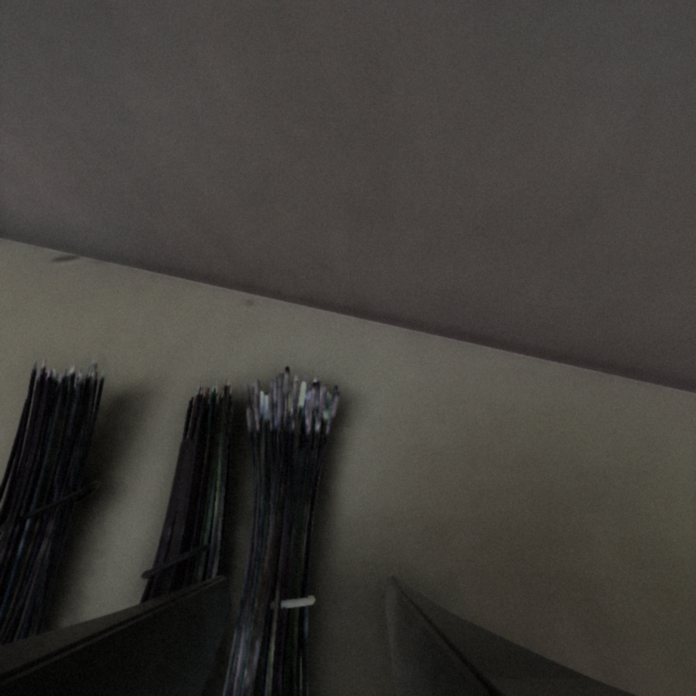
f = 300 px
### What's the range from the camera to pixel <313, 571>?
Roughly 0.105 metres from the viewpoint.

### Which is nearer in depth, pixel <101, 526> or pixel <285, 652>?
I'd say pixel <285, 652>.

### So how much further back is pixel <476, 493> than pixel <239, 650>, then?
Roughly 0.037 metres.

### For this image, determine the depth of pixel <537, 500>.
Around 0.117 metres.

